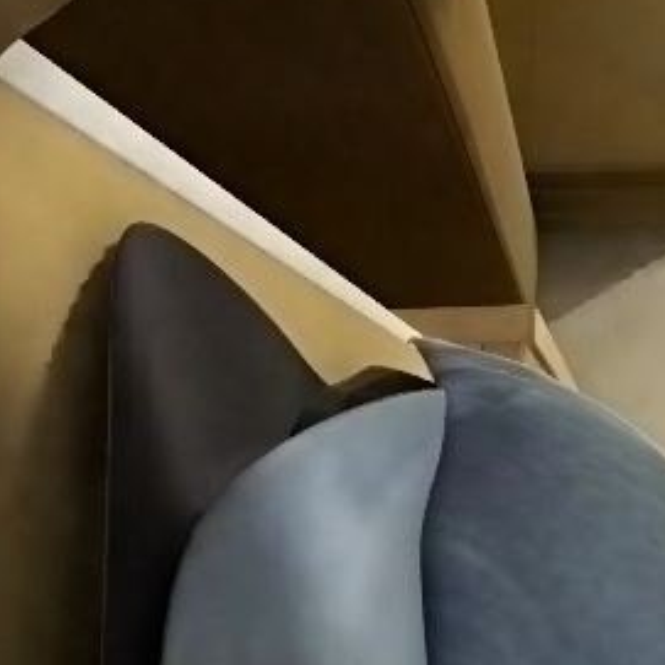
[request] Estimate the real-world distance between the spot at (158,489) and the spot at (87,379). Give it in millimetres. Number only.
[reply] 32
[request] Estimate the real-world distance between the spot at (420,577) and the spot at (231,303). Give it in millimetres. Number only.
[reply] 71
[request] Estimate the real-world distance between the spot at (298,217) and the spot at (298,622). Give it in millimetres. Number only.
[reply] 547
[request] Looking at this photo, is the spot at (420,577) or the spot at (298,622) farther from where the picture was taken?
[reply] spot at (420,577)
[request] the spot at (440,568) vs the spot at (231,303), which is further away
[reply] spot at (231,303)
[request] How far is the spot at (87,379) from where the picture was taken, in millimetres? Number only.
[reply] 143
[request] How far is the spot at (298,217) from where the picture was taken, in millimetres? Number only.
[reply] 651
